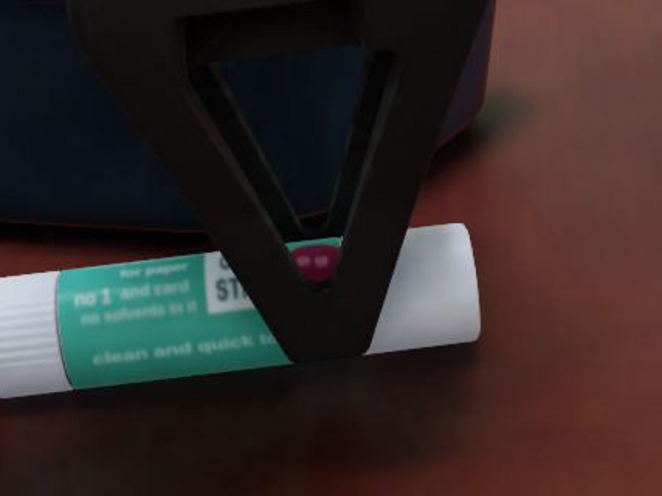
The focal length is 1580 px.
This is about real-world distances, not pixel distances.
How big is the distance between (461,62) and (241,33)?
0.036 m

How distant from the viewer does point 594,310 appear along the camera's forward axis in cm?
31.3

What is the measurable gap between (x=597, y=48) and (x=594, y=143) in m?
0.114

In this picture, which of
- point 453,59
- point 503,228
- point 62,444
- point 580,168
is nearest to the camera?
point 453,59

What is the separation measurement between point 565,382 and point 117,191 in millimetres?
138

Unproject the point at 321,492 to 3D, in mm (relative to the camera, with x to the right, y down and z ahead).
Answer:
(-1, 39, 253)

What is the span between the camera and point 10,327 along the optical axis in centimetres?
28.9

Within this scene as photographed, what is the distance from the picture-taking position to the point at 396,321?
0.290m

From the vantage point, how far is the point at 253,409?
0.936 ft

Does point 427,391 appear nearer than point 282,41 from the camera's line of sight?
No

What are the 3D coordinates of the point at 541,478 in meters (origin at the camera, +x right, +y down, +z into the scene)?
(0.033, 0.036, 0.250)

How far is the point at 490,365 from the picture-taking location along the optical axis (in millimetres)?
293

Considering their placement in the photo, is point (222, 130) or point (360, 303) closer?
point (360, 303)

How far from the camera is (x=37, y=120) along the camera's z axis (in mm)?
378

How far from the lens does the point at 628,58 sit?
1.680 ft

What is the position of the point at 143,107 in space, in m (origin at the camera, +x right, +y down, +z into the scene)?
(-0.030, -0.023, 0.256)

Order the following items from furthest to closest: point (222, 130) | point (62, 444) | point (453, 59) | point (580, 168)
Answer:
point (580, 168) → point (222, 130) → point (62, 444) → point (453, 59)

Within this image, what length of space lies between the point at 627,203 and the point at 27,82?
0.473 ft

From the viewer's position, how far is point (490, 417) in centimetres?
27.2

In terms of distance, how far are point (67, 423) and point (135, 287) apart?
1.09 inches

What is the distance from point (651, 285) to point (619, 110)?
0.139 meters

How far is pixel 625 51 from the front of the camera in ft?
1.708

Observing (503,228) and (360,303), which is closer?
(360,303)
